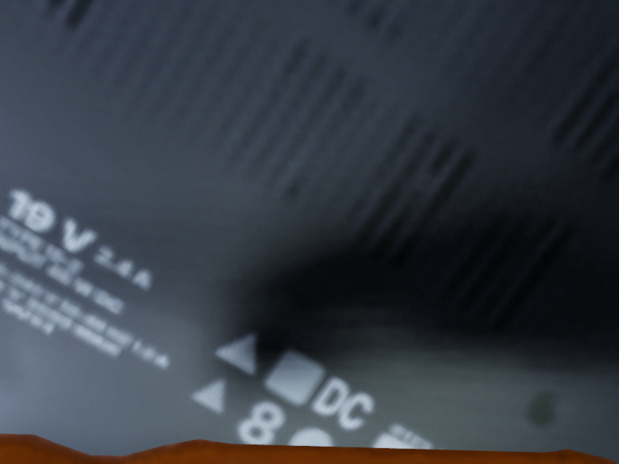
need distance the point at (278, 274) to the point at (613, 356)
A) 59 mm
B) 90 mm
A
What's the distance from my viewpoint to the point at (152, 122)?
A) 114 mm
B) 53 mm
A
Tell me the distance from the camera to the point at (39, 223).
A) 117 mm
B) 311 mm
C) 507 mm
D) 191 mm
A
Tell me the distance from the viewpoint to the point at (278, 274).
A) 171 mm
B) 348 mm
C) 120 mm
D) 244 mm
C
